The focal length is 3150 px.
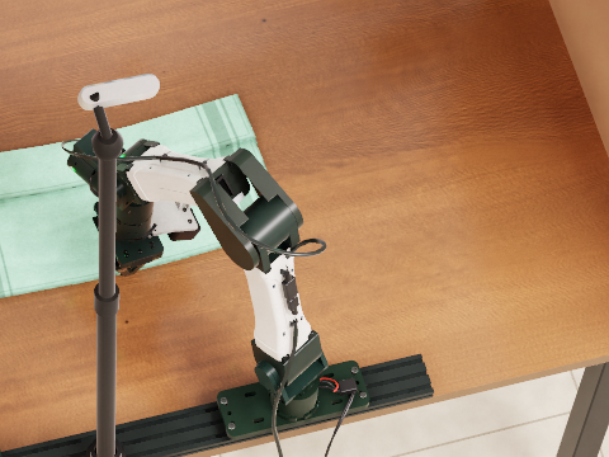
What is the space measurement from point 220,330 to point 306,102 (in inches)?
15.34

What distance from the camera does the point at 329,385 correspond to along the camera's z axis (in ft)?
13.988

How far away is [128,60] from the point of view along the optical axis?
178.55 inches

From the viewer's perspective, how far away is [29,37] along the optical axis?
14.903 feet

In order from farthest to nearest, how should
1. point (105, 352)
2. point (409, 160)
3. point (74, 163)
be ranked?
point (409, 160) → point (74, 163) → point (105, 352)

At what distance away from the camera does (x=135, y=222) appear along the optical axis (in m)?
4.206

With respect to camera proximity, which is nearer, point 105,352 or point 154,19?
point 105,352

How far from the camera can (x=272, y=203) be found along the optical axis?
394.7cm

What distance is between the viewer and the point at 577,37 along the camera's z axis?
452.2cm

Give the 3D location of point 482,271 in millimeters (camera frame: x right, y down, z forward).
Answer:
(250, 59, 4409)

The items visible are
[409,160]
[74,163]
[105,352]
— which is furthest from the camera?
[409,160]

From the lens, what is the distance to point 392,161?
14.711 feet

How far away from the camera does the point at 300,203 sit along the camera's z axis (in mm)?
4441

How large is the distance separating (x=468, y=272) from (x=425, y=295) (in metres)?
0.072

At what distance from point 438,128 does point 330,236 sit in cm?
23.9

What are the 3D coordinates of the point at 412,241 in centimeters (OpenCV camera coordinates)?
(15.2, 1.9, 442.4)

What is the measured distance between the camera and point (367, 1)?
4610mm

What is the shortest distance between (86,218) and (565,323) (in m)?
0.682

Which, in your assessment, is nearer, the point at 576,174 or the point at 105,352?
the point at 105,352

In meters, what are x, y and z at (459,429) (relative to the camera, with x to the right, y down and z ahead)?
(0.253, 0.327, 5.122)

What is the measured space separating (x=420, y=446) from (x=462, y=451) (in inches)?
2.69

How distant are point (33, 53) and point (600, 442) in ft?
3.423
